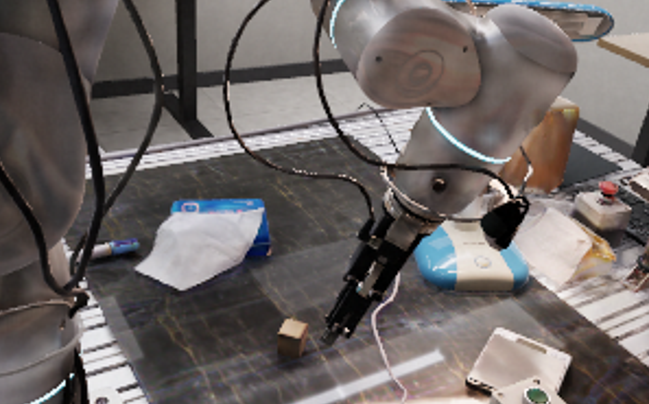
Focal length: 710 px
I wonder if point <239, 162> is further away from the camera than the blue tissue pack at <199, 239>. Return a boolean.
true
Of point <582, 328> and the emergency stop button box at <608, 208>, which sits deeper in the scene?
emergency stop button box at <608, 208>
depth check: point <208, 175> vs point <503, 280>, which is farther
point <208, 175>
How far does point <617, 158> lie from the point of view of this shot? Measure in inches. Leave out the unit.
58.7
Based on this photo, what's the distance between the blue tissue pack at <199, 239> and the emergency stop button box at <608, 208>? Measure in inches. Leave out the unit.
25.8
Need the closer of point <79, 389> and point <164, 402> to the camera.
point <79, 389>
